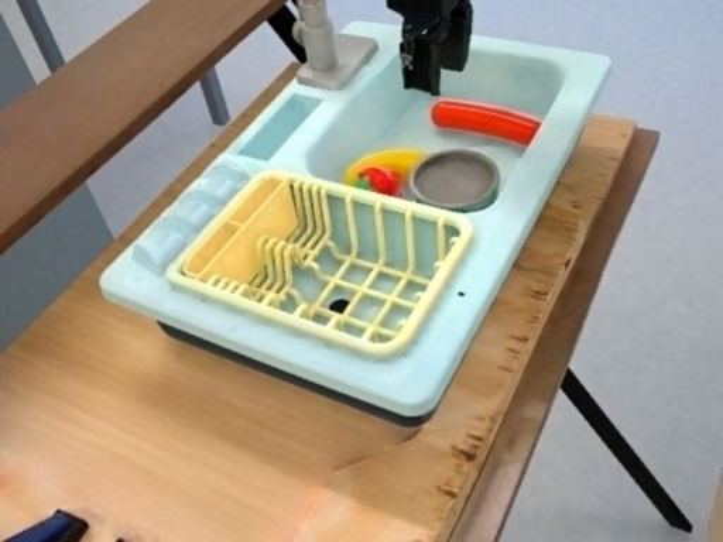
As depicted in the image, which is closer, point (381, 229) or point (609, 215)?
point (381, 229)

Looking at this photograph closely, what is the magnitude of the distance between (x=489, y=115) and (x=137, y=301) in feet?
1.123

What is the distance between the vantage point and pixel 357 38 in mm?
696

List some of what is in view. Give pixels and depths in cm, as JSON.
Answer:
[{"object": "gray faucet", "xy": [348, 67], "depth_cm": 66.3}, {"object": "red sausage shaped toy", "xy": [453, 119], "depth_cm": 66.8}, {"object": "yellow dish rack", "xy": [237, 230], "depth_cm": 54.0}]

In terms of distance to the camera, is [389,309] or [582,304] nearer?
[389,309]

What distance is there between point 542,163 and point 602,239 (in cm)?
11.0

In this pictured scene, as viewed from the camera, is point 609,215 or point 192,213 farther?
point 609,215

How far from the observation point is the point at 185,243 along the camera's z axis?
1.747 feet

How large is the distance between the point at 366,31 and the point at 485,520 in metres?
0.471

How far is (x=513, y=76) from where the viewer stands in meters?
0.672

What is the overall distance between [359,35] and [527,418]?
0.405m

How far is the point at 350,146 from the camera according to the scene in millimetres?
653

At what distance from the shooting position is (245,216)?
556mm

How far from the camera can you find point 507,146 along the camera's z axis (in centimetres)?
66.3

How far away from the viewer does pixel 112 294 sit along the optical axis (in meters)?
0.514

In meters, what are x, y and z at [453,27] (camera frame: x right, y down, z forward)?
(0.074, -0.196, 0.598)

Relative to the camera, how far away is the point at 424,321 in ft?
1.497

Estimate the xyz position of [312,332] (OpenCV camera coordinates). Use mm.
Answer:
(-30, 38, 455)
